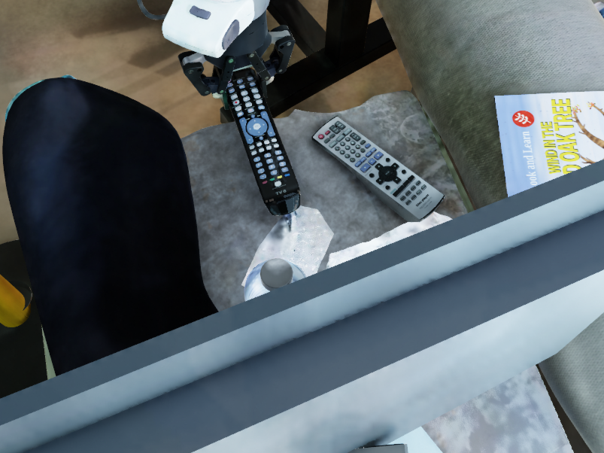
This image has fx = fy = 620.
From this vantage point, how far off is the silver remote control located at 405,185? Roughly 31.2 inches from the viewpoint.
Point 399,265 — depth? 11.9 inches, roughly.
What's the as-the-crow-flies distance from the silver remote control located at 405,185 to the dark bolster located at 99,171? Estimated: 14.5 inches.
Could you estimate how far point 534,278 is from the camera? Roughly 13.7 inches.
How far back from the lens is the dark bolster located at 99,171? It's 25.1 inches away.
